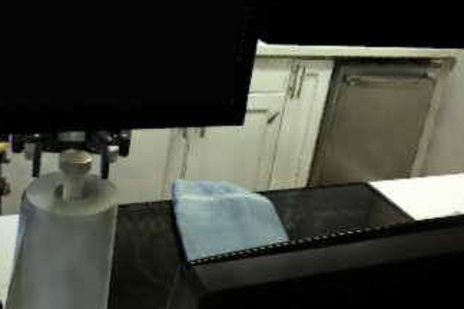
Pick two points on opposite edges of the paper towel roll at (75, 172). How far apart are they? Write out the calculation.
Physical size: about 5.7 cm
Edges: (75, 149), (75, 200)
Size in pixels = 200 - 149 = 51 px
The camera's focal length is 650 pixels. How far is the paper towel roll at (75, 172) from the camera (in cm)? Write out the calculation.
Distance from the camera = focal length * physical size / size in pixels = 650 * 5.7 / 51 = 72.6 cm
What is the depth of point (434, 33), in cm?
57.7
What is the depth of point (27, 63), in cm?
42.7
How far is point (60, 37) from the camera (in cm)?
43.0
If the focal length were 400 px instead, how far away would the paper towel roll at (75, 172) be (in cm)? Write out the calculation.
Distance from the camera = focal length * physical size / size in pixels = 400 * 5.7 / 51 = 44.7 cm
